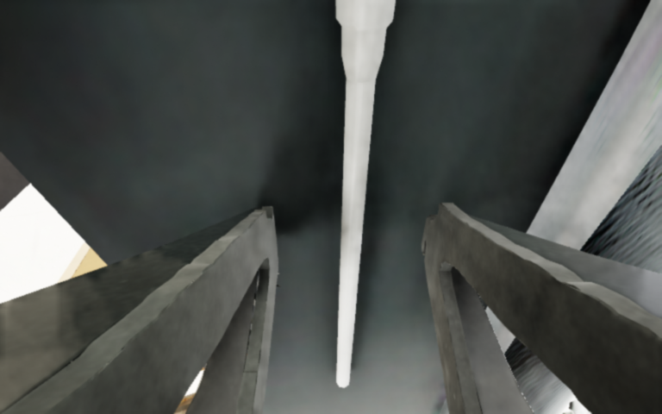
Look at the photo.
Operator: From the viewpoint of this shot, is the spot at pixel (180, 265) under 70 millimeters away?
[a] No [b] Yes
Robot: [b]
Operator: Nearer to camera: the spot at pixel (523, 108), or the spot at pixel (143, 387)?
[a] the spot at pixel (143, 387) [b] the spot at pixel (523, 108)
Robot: [a]
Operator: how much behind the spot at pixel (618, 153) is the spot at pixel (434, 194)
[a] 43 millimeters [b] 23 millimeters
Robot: [b]
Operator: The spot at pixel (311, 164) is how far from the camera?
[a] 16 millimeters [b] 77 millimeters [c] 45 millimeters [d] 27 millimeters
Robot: [b]
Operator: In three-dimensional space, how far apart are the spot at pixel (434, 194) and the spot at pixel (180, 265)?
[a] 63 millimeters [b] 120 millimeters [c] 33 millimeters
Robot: [a]
